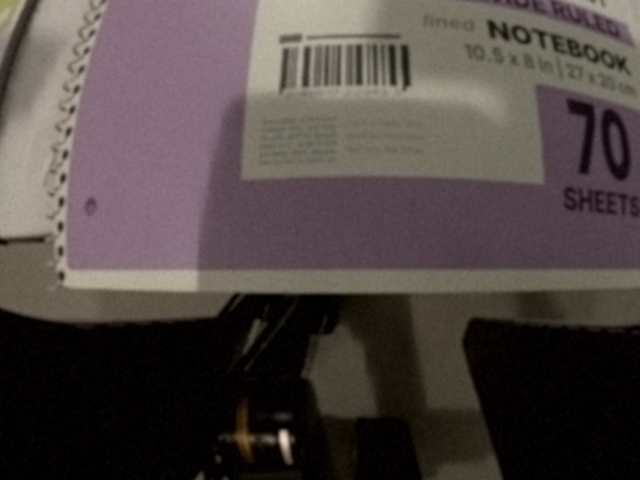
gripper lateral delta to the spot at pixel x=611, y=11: Right: 9.3 cm
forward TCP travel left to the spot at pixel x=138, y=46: 3.1 cm
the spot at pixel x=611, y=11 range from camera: 7.1 cm
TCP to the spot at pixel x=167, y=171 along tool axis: 0.7 cm
